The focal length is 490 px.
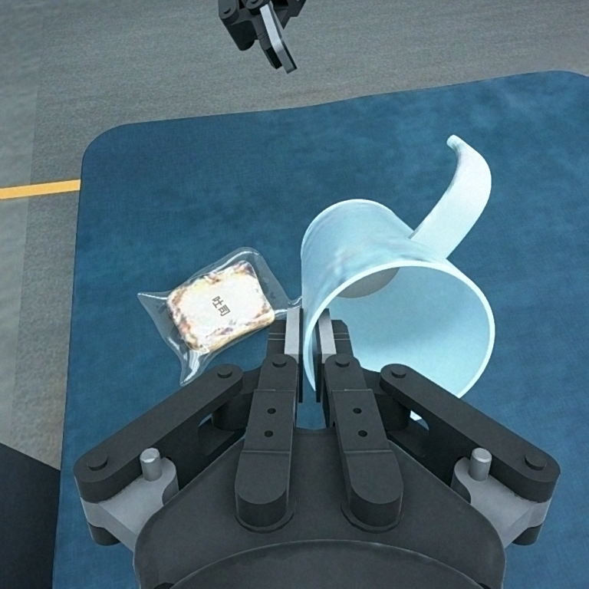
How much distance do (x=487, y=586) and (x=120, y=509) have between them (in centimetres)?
8.6

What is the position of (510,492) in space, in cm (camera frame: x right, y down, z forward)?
(5.6, 5.2, 12.6)

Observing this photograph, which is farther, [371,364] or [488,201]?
[488,201]

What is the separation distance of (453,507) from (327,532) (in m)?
0.031

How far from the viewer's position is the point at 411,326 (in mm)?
252

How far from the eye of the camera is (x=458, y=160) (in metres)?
0.198

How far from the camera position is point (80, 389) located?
17.78 inches

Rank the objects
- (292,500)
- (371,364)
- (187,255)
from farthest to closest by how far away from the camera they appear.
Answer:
(187,255), (371,364), (292,500)

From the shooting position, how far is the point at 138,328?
0.483 metres

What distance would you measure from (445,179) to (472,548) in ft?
1.759

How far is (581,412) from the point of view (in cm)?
43.9

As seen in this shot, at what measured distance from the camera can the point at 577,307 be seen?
19.45 inches

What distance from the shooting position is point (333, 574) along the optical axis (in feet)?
0.239

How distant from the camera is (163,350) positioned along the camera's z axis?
1.546ft

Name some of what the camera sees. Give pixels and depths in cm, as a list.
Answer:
- clear bag [246,294]: 47.7 cm

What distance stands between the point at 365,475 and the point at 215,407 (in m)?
0.056

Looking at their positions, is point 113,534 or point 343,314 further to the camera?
point 343,314

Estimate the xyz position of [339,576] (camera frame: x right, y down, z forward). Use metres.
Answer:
(0.007, 0.042, 0.072)
